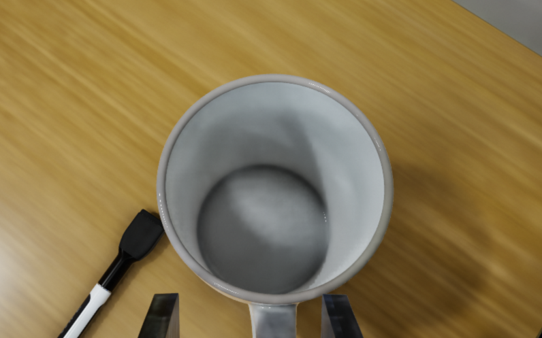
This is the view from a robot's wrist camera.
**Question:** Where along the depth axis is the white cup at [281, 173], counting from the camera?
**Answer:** 33.0 cm

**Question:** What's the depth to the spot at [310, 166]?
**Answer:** 30.6 cm

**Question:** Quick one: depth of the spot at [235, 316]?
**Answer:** 31.5 cm

